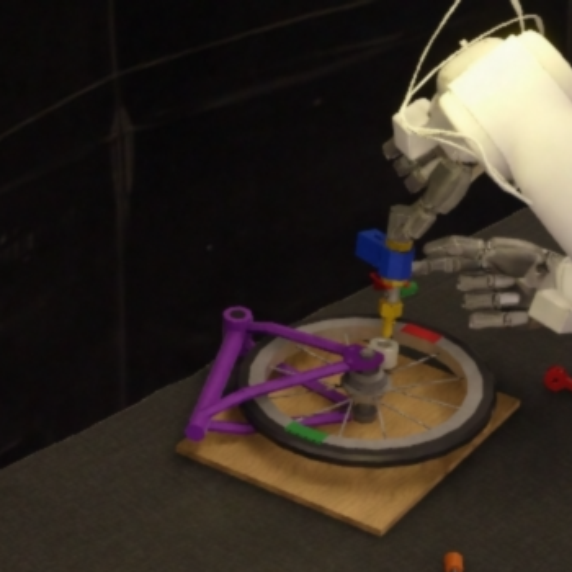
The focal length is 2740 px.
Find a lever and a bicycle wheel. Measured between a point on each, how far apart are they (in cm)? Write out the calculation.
Lever: at (561, 383), depth ≈ 297.7 cm
Bicycle wheel: at (379, 411), depth ≈ 286.4 cm
Gap in the image plane ≈ 20.3 cm
Depth gap = 297.7 - 286.4 = 11.3 cm
Distance = √(gap in the image plane² + depth gap²) = √(20.3² + 11.3²) = 23.2 cm
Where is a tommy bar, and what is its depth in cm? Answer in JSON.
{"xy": [456, 567], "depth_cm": 269.6}
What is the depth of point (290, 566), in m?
2.715
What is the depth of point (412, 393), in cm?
296.1
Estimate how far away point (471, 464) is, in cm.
286.7
